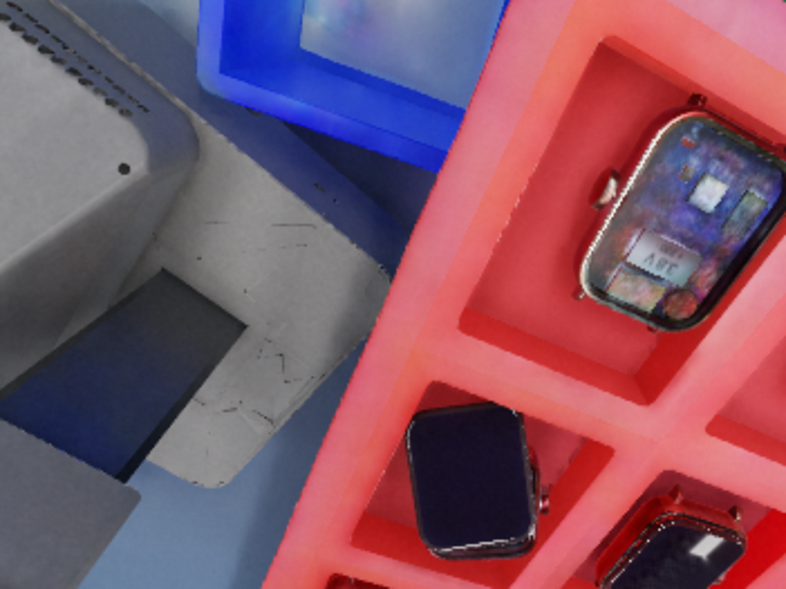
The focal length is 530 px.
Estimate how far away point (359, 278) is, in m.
0.672
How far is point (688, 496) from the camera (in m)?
0.171
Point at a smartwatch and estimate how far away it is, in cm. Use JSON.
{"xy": [672, 574], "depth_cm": 17.1}
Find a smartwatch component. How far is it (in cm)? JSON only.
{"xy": [462, 484], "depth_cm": 14.5}
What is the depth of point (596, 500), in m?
0.152
